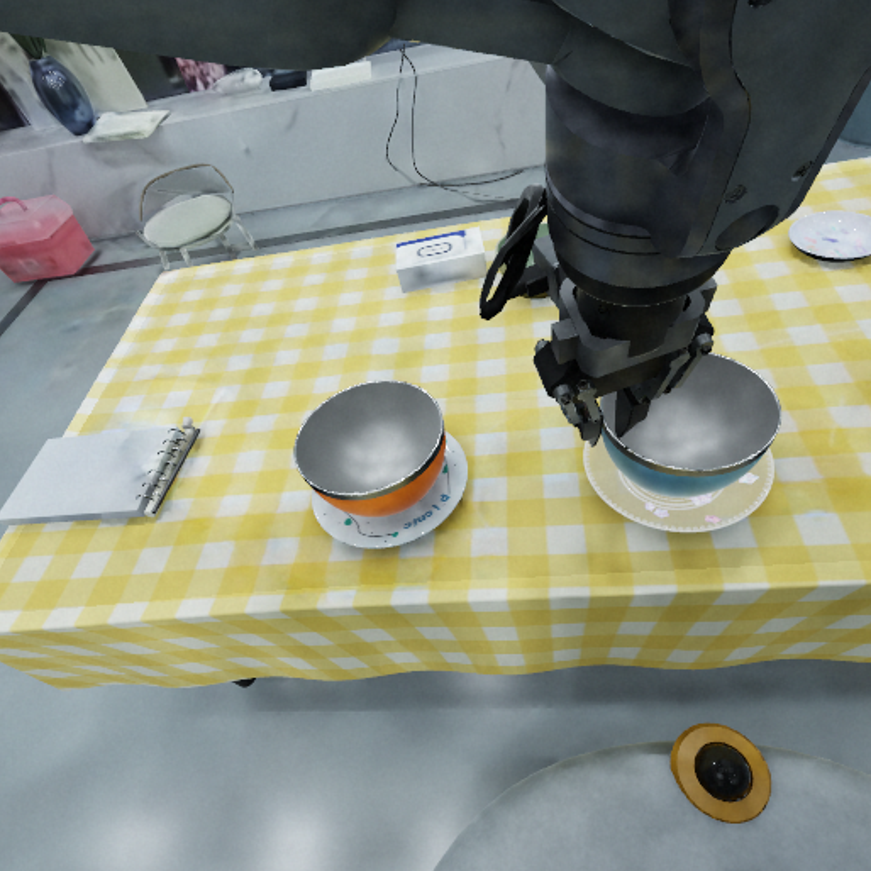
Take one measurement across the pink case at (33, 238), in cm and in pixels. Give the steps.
True size ≈ 31.9 cm
Edges: (5, 273), (64, 201)
Apparent size = √((64 - 5)² + (273 - 201)²) = 93 px
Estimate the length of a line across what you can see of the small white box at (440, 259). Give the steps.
True size ≈ 10.7 cm
Edges: (396, 269), (484, 251)
Apparent size = √((484 - 396)² + (269 - 251)²) = 90 px
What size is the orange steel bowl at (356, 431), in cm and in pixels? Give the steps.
True size ≈ 12.4 cm
Edges: (293, 448), (445, 448)
Apparent size = 445 - 293 = 152 px
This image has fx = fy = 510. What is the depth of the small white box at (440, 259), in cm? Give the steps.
Depth = focal length · true size / apparent size = 510 · 10.7 / 90 = 60.6 cm
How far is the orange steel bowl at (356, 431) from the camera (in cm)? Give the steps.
Depth = focal length · true size / apparent size = 510 · 12.4 / 152 = 41.6 cm
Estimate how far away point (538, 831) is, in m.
0.397
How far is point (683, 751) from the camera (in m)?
0.405
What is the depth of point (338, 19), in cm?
10.7
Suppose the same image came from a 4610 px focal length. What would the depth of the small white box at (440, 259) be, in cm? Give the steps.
Depth = focal length · true size / apparent size = 4610 · 10.7 / 90 = 548.1 cm
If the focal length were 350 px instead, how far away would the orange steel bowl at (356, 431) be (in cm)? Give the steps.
Depth = focal length · true size / apparent size = 350 · 12.4 / 152 = 28.6 cm
